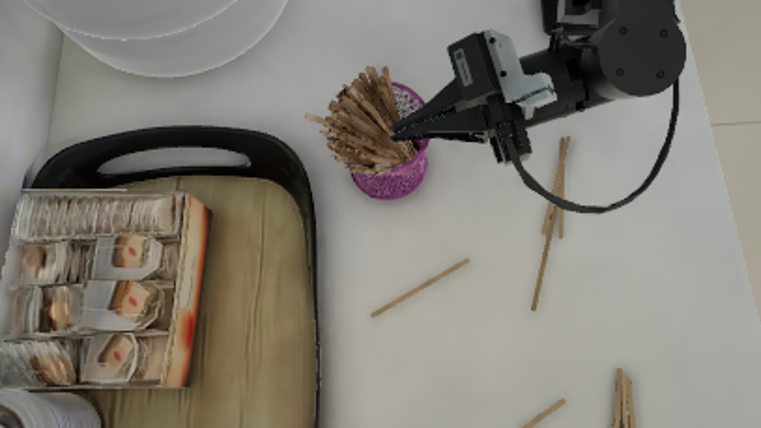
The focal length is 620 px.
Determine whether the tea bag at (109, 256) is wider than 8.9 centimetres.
no

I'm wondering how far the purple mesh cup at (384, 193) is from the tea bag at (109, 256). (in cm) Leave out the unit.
24.9

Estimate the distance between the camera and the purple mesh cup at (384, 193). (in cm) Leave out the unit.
60.9

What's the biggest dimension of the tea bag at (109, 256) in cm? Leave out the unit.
6.0

